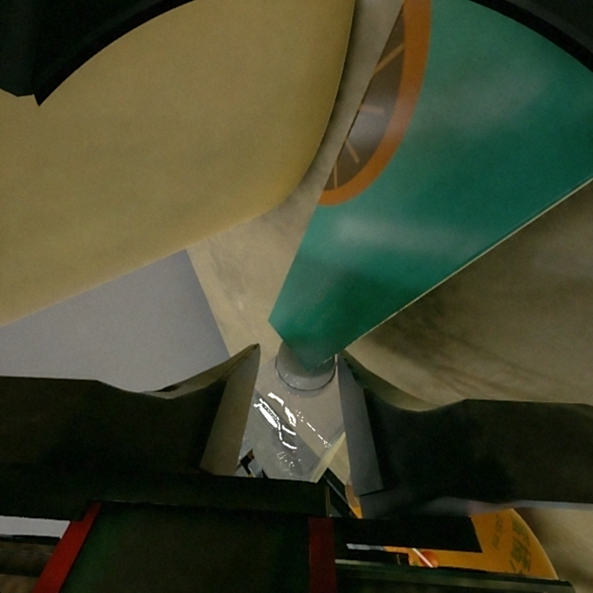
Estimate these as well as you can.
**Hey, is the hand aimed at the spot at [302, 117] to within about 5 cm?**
no

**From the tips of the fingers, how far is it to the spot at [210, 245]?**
About 20.8 cm straight-line.

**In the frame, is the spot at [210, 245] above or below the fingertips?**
The spot at [210, 245] appears above the fingertips in the frame.

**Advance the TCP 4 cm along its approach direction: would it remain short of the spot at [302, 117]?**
no

